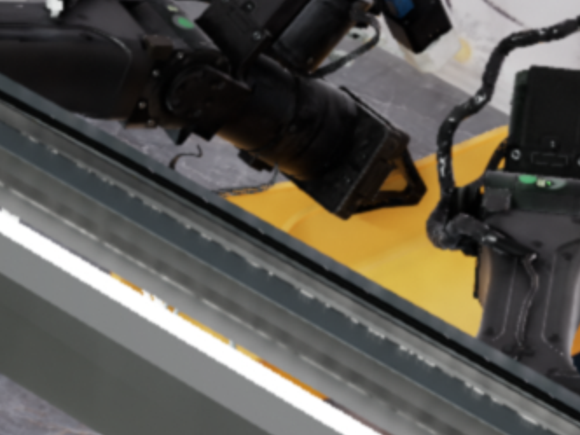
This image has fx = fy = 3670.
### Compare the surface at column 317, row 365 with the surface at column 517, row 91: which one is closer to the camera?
surface at column 317, row 365

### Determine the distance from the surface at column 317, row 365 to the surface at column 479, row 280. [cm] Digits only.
83

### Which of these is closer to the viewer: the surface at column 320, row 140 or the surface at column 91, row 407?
surface at column 91, row 407

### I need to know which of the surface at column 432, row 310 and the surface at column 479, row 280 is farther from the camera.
surface at column 432, row 310

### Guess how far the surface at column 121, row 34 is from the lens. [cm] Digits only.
216

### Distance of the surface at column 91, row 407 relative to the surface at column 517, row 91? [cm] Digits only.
92

